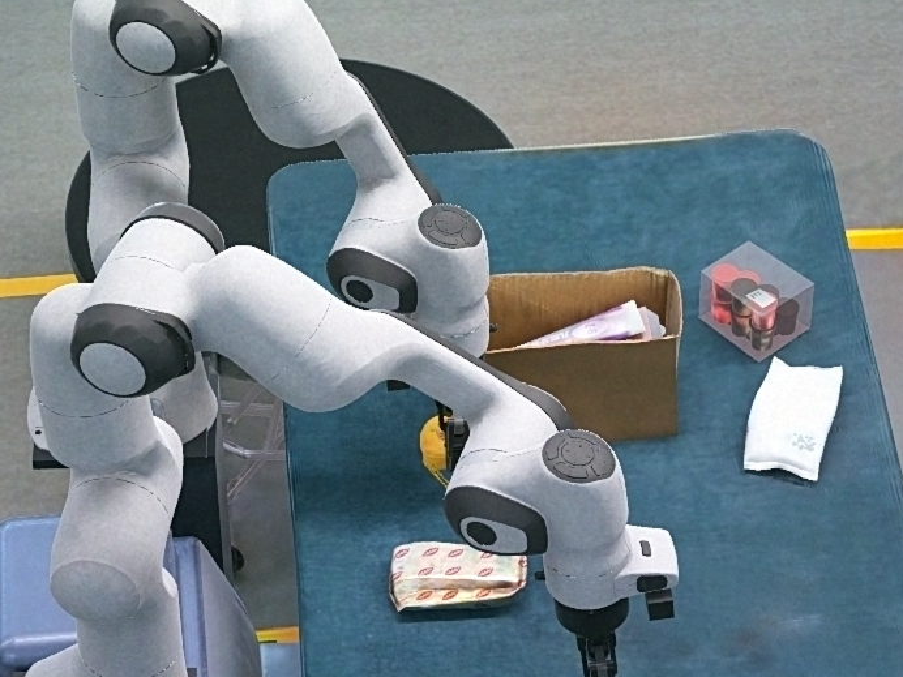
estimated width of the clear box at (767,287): 0.5 ft
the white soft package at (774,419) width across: 0.3 ft
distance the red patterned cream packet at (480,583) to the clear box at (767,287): 1.8 ft
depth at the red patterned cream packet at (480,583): 14.1 ft
